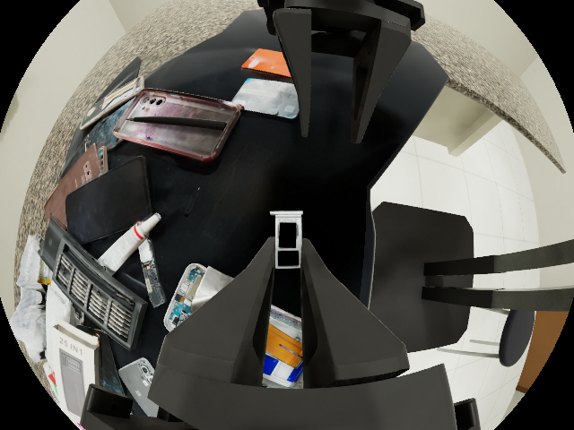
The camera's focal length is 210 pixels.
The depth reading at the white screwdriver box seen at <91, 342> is 13.0 centimeters.
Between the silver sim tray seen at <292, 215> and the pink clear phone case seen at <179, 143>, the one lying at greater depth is the pink clear phone case.
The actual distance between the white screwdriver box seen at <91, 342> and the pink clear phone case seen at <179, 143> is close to 26.9 centimeters.
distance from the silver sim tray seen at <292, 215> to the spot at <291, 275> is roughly 8.0 centimeters
